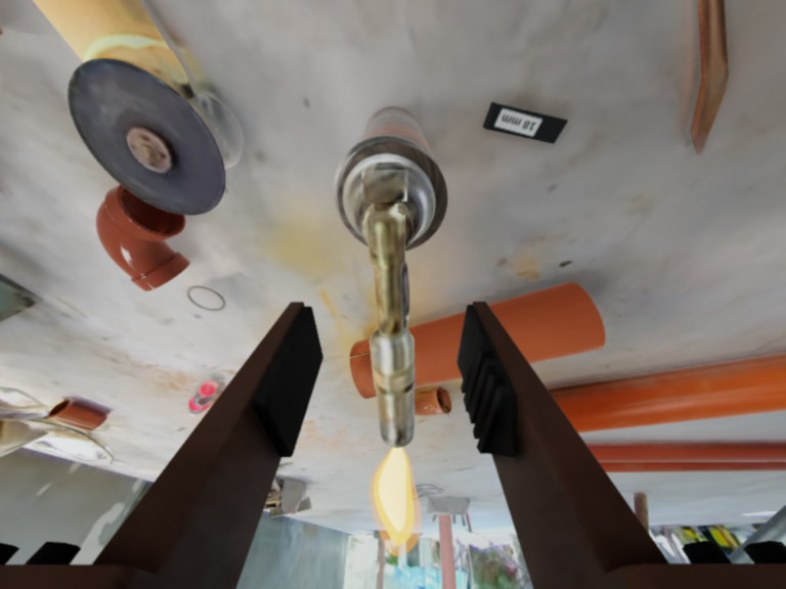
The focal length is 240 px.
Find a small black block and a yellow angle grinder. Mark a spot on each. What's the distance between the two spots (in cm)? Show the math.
Small black block: pixel (546, 128), depth ≈ 24.3 cm
Yellow angle grinder: pixel (133, 76), depth ≈ 16.1 cm
Difference across the image ≈ 32.8 cm
Depth difference = 24.3 - 16.1 = 8.2 cm
Straight-line distance = √(difference across the image² + depth difference²) = √(32.8² + 8.2²) = 33.8 cm
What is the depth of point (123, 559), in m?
0.032
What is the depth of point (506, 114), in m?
0.235
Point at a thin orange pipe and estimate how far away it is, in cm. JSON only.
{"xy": [767, 450], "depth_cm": 90.6}
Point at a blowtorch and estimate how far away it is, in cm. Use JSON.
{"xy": [368, 199], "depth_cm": 9.4}
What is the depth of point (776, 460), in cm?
90.2
